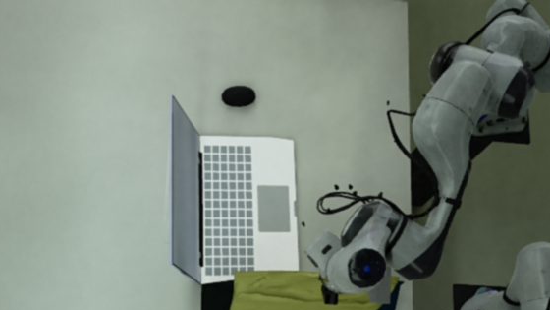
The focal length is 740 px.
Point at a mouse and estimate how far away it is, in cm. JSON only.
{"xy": [235, 95], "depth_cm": 193.2}
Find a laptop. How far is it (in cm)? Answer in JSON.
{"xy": [221, 213], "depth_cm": 186.1}
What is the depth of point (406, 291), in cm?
189.9
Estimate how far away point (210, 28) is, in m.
2.006
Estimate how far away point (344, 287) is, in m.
1.347
